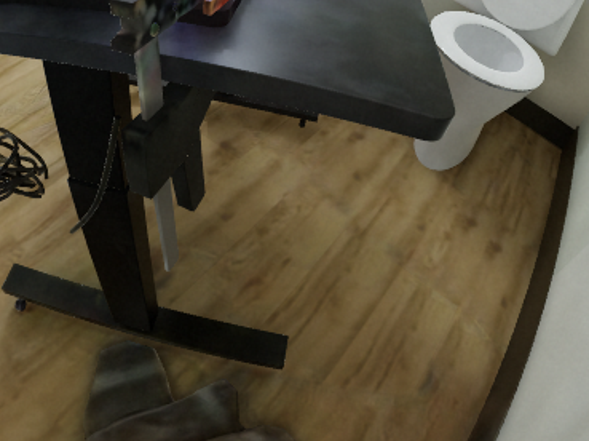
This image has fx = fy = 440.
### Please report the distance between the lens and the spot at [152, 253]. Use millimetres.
approximately 991 millimeters

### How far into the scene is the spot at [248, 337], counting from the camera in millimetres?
approximately 842 millimeters

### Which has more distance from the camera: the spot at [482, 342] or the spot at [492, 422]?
the spot at [482, 342]

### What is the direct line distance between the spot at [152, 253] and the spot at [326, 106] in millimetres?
approximately 831 millimeters

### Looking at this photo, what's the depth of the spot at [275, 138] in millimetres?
approximately 1304 millimeters

